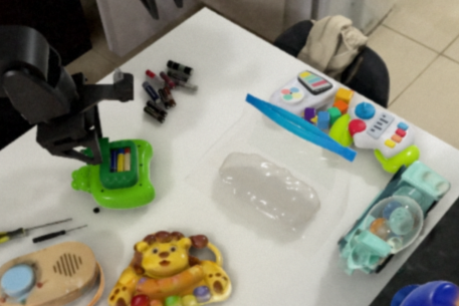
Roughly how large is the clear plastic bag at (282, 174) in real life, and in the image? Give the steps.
True span ≈ 22.2 cm
Opposite edges: (221, 136), (344, 213)
Span in pixels = √((344 - 221)² + (213 - 136)²) = 145 px
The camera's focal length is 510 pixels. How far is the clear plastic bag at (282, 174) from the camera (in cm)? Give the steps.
Depth = focal length × true span / span in pixels = 510 × 22.2 / 145 = 78.1 cm
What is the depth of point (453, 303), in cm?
42.7
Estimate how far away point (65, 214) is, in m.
0.784
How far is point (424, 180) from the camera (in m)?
0.678
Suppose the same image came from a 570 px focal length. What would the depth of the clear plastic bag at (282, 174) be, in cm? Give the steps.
Depth = focal length × true span / span in pixels = 570 × 22.2 / 145 = 87.3 cm
